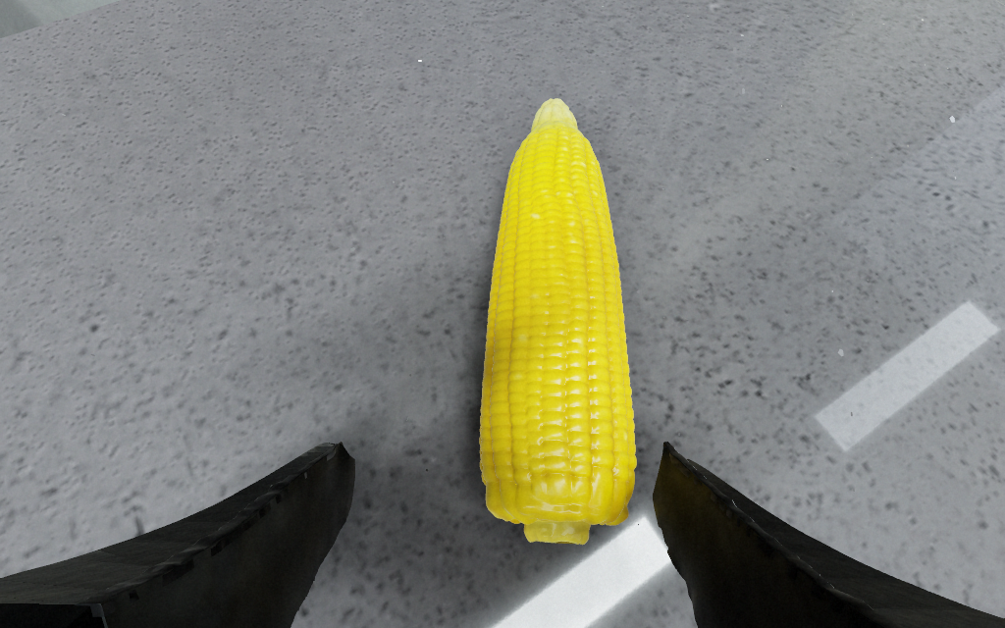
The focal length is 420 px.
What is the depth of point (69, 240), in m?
0.182
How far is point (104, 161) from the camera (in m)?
0.199
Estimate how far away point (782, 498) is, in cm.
14.4
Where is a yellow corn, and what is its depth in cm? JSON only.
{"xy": [552, 199], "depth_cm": 14.1}
